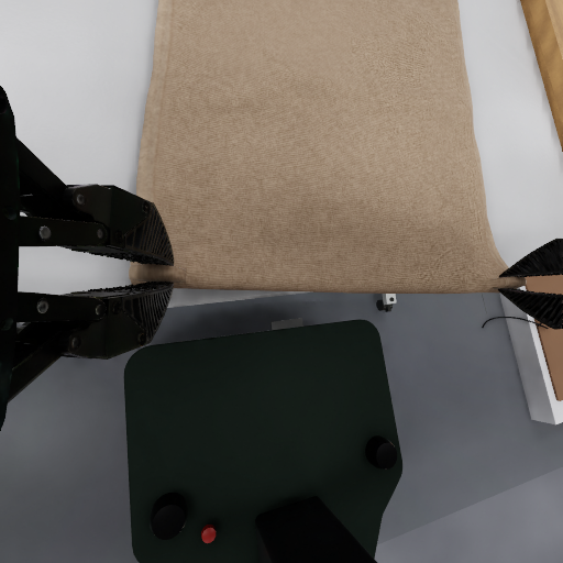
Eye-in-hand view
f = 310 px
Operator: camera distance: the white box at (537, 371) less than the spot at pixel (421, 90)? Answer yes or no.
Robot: no
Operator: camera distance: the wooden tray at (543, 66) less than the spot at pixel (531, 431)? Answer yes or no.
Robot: yes
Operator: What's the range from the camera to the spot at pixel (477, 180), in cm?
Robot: 32.6cm
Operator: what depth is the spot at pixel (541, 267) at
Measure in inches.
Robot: 10.3in
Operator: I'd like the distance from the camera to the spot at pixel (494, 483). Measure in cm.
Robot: 119.9cm
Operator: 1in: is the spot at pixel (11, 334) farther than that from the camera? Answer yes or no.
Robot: yes
